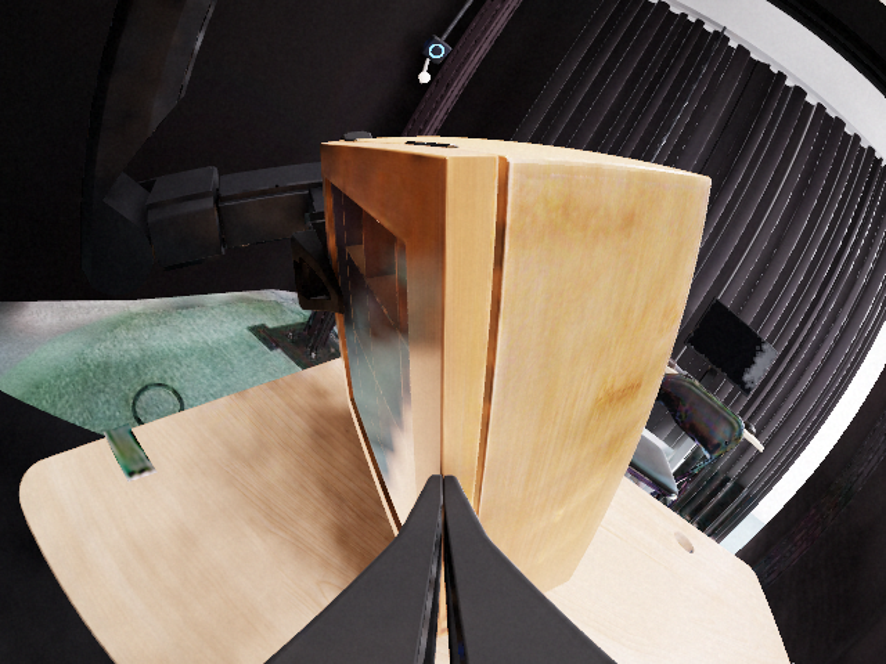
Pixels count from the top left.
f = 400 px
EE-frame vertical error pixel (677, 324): 3.8 centimetres up
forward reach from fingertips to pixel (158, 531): 2.3 centimetres
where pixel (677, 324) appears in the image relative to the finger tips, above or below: Above
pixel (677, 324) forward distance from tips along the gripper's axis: 2.9 centimetres
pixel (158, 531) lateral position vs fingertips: 15.5 centimetres to the left
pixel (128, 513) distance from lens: 15.3 centimetres
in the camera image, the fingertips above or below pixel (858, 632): Above
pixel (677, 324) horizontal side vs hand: Right
